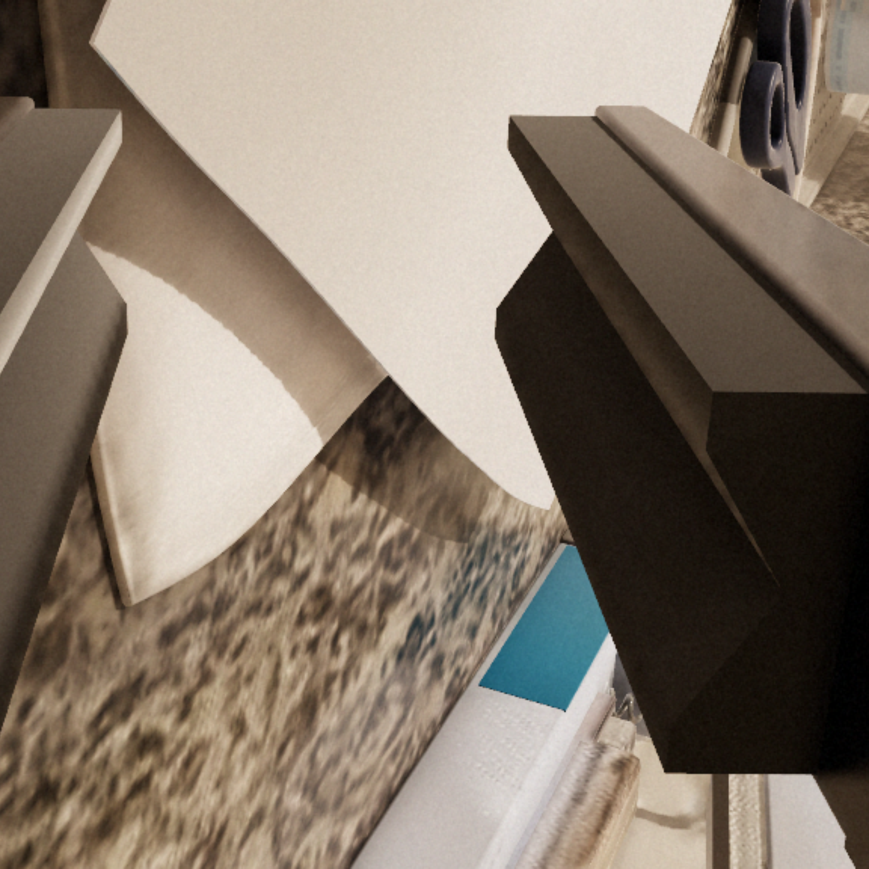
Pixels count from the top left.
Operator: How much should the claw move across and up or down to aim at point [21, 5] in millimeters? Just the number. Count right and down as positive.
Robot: [-33, -13]
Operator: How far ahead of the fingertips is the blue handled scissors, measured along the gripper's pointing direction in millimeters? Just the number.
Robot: 402
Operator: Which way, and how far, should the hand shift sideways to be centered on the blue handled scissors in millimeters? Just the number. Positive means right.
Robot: 168
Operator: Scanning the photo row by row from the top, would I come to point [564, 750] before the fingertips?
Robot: No
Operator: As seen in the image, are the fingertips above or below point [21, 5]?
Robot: Below
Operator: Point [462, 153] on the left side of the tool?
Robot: No
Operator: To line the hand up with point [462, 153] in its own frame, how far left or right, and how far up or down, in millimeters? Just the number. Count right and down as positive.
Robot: [28, 20]
